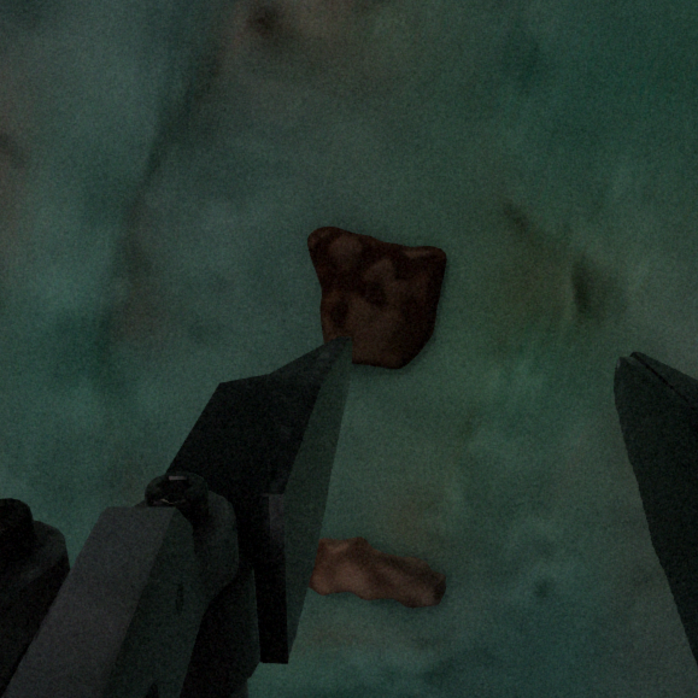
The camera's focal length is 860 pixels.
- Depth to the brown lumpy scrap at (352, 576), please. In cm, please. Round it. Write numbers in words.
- twenty centimetres
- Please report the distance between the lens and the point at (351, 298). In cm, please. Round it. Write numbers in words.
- seventeen centimetres
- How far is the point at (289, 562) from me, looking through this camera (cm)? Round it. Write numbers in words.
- nine centimetres
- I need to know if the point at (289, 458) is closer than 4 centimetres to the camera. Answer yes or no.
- no
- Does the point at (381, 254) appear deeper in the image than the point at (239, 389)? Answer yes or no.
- yes
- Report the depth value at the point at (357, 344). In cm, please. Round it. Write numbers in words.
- eighteen centimetres
